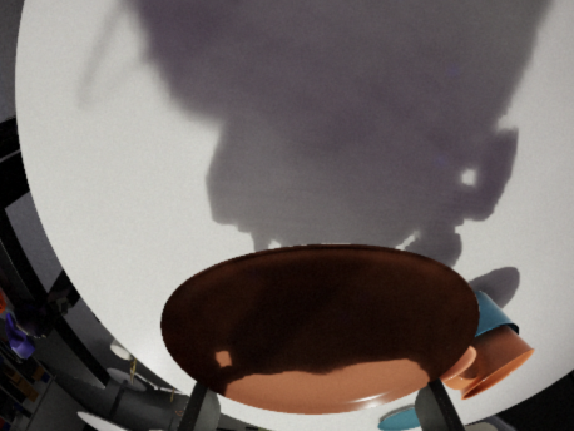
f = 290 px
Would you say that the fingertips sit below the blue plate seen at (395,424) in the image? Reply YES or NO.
NO.
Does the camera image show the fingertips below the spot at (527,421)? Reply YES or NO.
NO.
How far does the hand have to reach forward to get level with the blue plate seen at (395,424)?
137 millimetres.
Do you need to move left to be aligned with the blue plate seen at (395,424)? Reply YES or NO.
NO.
